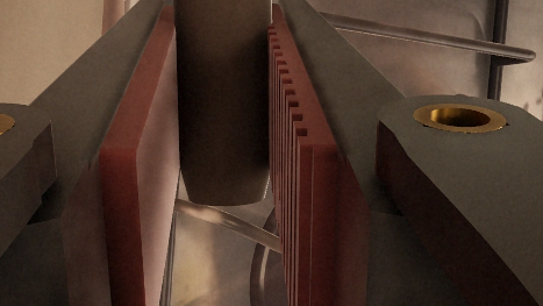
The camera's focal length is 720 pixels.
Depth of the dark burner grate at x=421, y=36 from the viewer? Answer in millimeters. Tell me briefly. I'd estimate 332 mm.
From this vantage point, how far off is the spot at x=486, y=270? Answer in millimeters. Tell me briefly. 33 mm or so.
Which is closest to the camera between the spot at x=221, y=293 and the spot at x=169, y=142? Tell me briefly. That's the spot at x=169, y=142.
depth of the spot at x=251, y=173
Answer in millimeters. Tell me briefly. Roughly 107 mm from the viewpoint.
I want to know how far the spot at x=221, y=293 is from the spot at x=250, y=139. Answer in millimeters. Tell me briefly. It's about 236 mm.
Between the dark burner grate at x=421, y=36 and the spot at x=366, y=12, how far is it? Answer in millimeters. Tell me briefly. 43 mm
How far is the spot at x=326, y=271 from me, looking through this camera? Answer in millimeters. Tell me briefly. About 64 mm.
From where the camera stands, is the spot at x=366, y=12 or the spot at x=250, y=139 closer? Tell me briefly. Going with the spot at x=250, y=139.
